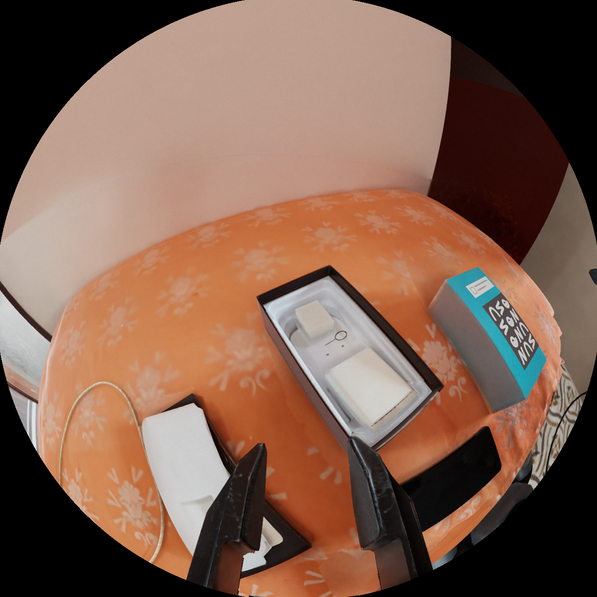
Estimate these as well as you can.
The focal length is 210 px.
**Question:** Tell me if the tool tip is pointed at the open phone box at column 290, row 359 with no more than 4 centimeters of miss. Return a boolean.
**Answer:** True

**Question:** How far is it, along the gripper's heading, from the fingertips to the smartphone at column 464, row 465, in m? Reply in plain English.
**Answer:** To be level with the smartphone at column 464, row 465, the gripper must still advance 0.015 meters.

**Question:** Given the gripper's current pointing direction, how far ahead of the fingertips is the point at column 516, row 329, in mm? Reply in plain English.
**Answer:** The fingertips would draw even with the point at column 516, row 329 after a forward move of 88 millimeters.

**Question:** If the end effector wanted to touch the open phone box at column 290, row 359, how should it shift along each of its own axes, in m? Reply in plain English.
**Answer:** The fingertips will meet the open phone box at column 290, row 359 after a gripper-frame move of 0.011 meters to the left, 0.012 meters down and 0.105 meters forward.

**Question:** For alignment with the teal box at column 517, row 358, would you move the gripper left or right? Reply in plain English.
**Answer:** From the hand's current position, the teal box at column 517, row 358 is to the right.

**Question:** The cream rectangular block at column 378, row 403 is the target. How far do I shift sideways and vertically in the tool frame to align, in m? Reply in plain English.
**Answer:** The alignment correction needed for the cream rectangular block at column 378, row 403 in the tool frame is 0.066 meters to the right and 0.039 meters down.

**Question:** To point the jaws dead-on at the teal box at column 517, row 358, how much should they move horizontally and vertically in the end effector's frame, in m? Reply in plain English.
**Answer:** Aligning the claw with the teal box at column 517, row 358 in the end effector's frame takes 0.252 meters to the right and 0.016 meters down.

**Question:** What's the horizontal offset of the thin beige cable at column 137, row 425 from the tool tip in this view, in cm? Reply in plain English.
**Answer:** With respect to the gripper tips, the lateral displacement of the thin beige cable at column 137, row 425 is 19.7 centimeters to the left.

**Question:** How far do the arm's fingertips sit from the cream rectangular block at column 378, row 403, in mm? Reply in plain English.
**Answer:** Straight-line range from the fingertips to the cream rectangular block at column 378, row 403: 102 millimeters.

